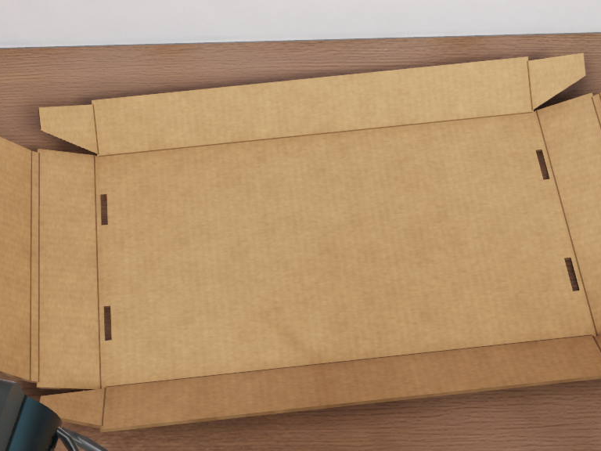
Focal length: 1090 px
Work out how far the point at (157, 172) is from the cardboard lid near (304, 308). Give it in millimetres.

149 mm.

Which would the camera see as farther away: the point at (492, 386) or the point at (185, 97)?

The point at (185, 97).

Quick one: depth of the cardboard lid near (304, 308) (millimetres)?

723 mm.

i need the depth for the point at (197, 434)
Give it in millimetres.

684 mm.

